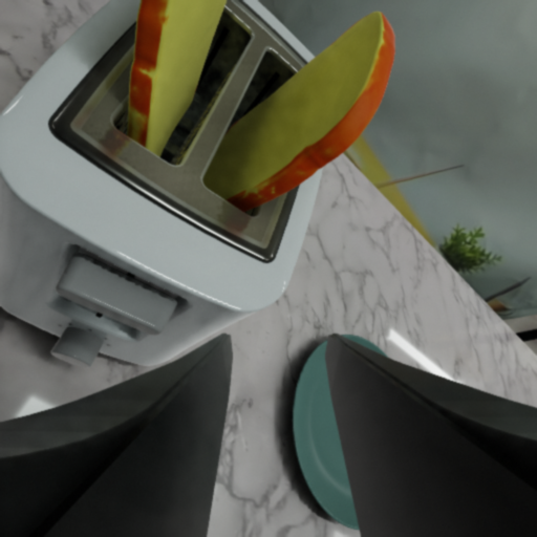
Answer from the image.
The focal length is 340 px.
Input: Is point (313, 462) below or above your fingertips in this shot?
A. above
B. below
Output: B
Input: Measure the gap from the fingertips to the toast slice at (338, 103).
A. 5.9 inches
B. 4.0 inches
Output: B
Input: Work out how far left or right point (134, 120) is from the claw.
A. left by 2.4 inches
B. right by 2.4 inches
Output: A
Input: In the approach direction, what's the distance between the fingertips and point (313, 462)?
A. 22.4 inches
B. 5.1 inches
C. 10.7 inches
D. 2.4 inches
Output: D
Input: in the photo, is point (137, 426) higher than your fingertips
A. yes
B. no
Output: B
